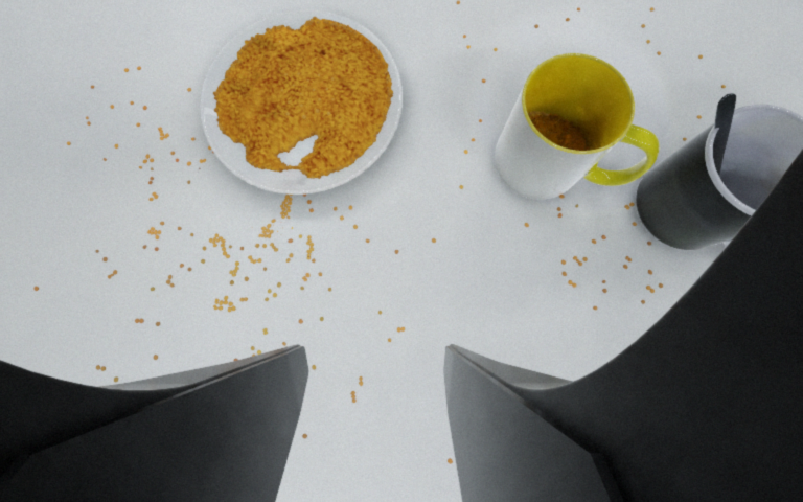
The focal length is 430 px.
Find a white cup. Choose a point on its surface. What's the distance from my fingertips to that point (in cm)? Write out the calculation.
Where the fingertips would meet: at (375, 357), depth ≈ 12.6 cm
White cup: at (544, 163), depth ≈ 33.3 cm
Ahead = object depth - fingertip depth = 33.3 - 12.6 = 20.7 cm
Right of the fingertips ≈ 11.7 cm
Down from the fingertips ≈ -9.8 cm
Total distance = √(ahead² + right² + down²) = √(20.7² + 11.7² + (-9.8)²) = 25.7 cm
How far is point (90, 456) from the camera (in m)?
0.042
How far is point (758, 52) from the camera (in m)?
0.436
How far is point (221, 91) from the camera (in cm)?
40.6
